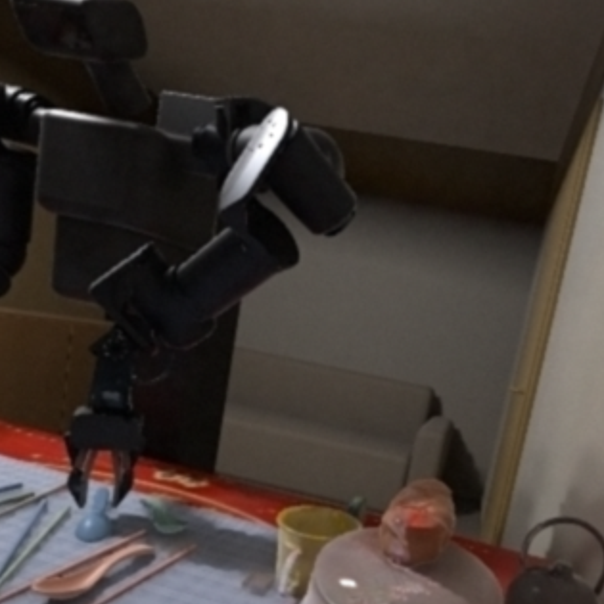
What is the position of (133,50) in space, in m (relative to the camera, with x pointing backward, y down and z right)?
(-0.928, -0.352, -0.223)

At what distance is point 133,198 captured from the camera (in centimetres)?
91.3

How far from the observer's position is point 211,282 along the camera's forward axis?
65.0cm

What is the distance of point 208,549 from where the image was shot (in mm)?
607

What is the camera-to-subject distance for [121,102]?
0.983m

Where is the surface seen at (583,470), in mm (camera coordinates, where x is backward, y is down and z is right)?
(-686, 296, 503)

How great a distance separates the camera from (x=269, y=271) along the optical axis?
0.631m

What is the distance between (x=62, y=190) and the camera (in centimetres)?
96.1

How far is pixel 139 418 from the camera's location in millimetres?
692

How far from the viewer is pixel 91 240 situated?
37.72 inches

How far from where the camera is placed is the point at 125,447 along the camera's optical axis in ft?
2.226
